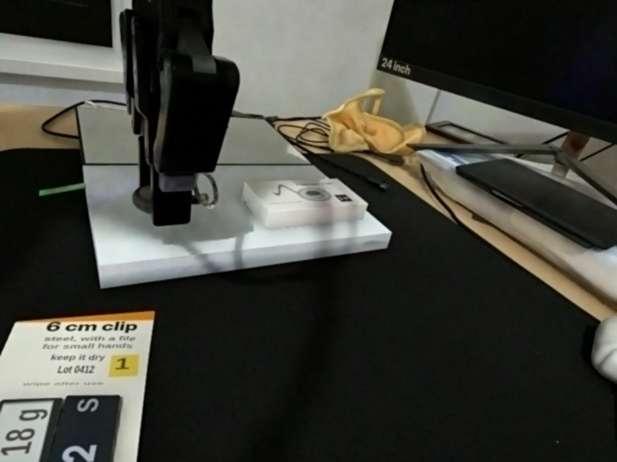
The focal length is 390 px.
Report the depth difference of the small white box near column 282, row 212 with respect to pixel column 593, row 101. -121 millimeters
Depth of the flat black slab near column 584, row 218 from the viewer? 377 millimeters
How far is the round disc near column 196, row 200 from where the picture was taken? 248 millimeters
